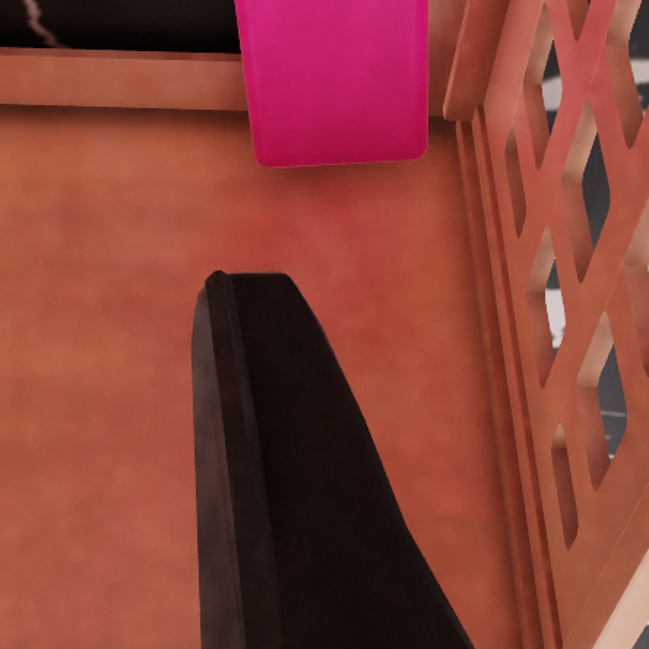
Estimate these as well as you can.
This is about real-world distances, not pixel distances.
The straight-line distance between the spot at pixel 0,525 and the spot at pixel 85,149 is 56 mm.
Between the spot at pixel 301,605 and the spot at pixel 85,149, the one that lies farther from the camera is the spot at pixel 85,149.
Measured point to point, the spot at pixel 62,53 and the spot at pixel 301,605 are 135 mm apart.
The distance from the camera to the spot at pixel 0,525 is 175 mm.
